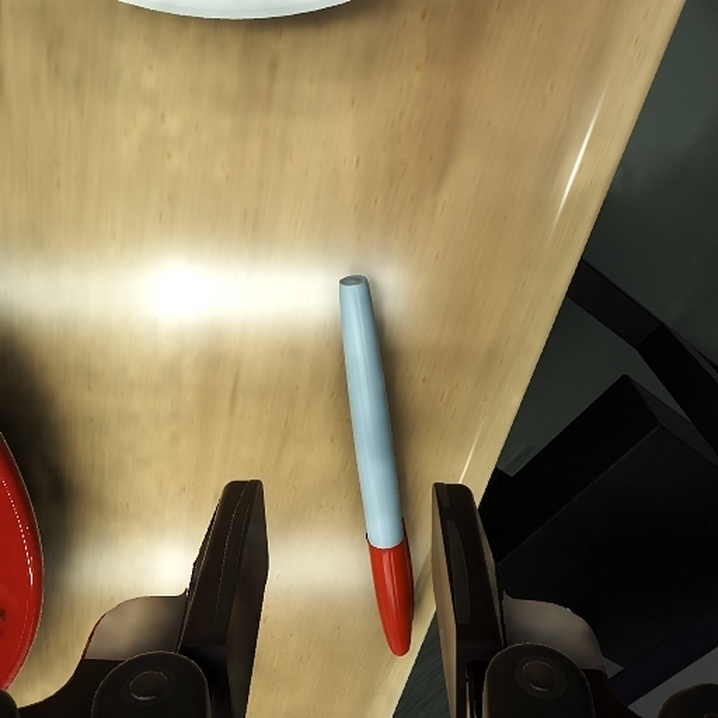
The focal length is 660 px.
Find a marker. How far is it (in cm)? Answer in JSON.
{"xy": [383, 518], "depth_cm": 19.6}
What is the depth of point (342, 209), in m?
0.163
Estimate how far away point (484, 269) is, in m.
0.171
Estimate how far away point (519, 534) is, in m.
0.874
